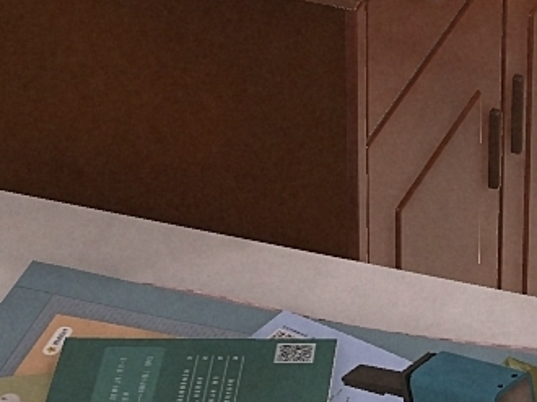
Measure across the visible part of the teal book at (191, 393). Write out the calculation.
True span ≈ 22.9 cm
Edge pixels: (48, 389), (328, 398)
Span in pixels = sqrt((328 - 48)^2 + (398 - 389)^2) = 280 px
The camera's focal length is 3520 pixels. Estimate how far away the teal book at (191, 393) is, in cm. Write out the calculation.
Distance from the camera = focal length * true span / span in pixels = 3520 * 22.9 / 280 = 287.9 cm
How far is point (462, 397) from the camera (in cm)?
263.6
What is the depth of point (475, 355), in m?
2.974
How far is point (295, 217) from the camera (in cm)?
316.3
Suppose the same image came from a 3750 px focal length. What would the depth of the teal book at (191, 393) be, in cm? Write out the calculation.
Distance from the camera = focal length * true span / span in pixels = 3750 * 22.9 / 280 = 306.7 cm
